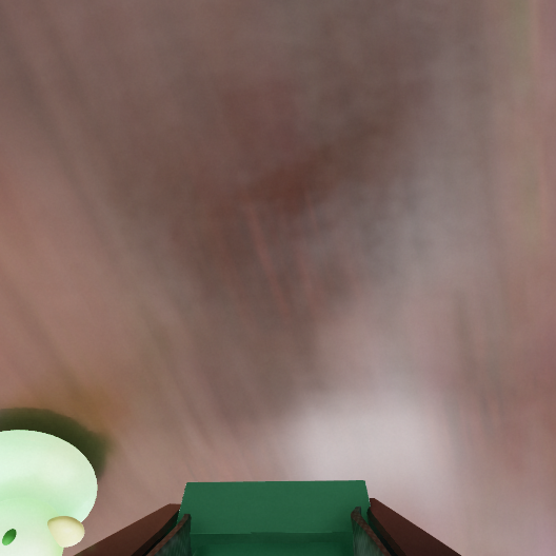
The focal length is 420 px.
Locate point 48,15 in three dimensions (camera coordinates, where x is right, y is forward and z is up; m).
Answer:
(-0.053, 0.100, 0.061)

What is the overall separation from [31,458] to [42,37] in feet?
0.39

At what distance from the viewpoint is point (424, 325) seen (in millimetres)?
132

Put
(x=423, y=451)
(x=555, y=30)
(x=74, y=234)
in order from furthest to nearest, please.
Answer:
(x=423, y=451), (x=74, y=234), (x=555, y=30)

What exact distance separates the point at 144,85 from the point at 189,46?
0.048 feet

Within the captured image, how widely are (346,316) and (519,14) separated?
0.09 m

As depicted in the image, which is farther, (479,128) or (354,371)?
(354,371)

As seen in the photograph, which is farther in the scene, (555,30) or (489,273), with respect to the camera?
(489,273)

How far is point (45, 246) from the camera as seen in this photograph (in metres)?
0.12

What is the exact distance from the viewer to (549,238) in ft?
0.39

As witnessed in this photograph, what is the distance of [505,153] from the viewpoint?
0.11 metres

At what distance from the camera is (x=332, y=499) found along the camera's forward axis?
0.07 m

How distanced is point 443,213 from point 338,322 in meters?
0.04

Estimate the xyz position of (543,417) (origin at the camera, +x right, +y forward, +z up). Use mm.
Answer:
(94, 146, -49)

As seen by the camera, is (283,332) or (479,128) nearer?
(479,128)

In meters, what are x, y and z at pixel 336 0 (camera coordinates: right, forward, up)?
(0.014, 0.097, 0.064)

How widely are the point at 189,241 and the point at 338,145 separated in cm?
4.9

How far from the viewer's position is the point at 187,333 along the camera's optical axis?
0.442 feet

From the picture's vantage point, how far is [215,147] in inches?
4.39

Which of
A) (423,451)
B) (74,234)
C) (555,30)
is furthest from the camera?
(423,451)

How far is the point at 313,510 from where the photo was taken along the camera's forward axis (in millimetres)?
68

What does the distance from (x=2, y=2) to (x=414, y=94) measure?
3.91 inches

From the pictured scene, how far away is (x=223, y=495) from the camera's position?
0.233ft
